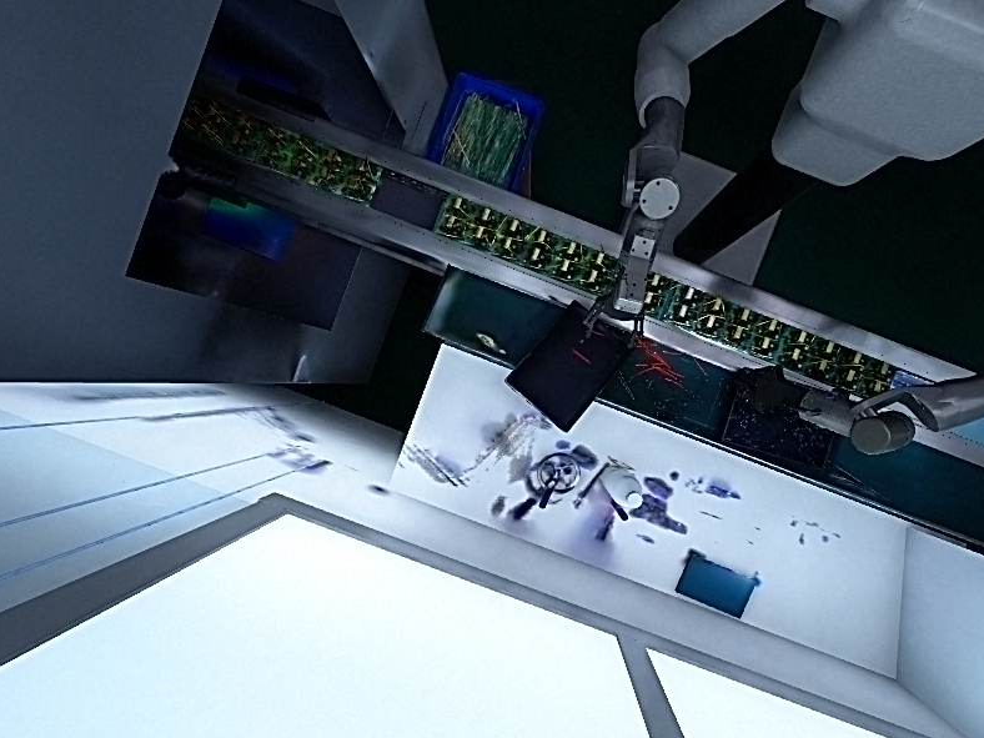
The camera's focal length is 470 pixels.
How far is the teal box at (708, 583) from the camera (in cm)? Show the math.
Actual span ≈ 17.3 cm
Opposite edges: (683, 572), (748, 600)
Span in the image = √((748 - 683)² + (600 - 572)²) = 71 px
Distance = focal length · actual span / span in the image = 470 · 17.3 / 71 = 114.5 cm
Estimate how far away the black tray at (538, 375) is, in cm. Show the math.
Actual span ≈ 23.9 cm
Opposite edges: (534, 407), (604, 323)
Span in the image = √((604 - 534)² + (407 - 323)²) = 109 px
Distance = focal length · actual span / span in the image = 470 · 23.9 / 109 = 103.1 cm
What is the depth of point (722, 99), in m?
1.806
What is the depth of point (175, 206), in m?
1.307
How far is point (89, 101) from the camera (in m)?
0.529
